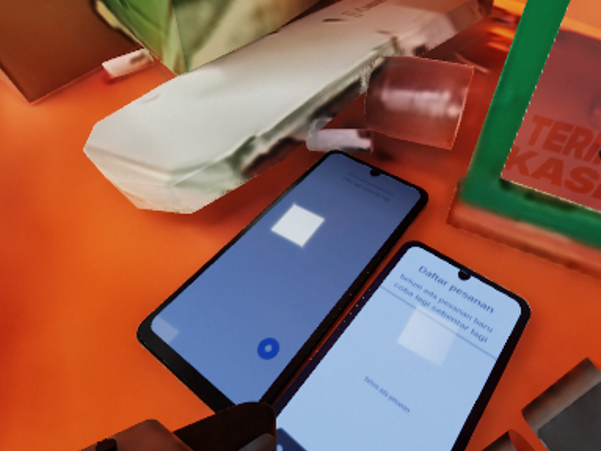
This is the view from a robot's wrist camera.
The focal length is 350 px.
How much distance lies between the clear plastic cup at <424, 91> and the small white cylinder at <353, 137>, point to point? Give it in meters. 0.054
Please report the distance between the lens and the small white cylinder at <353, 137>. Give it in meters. 0.241
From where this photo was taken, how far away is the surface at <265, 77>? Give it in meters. 0.275
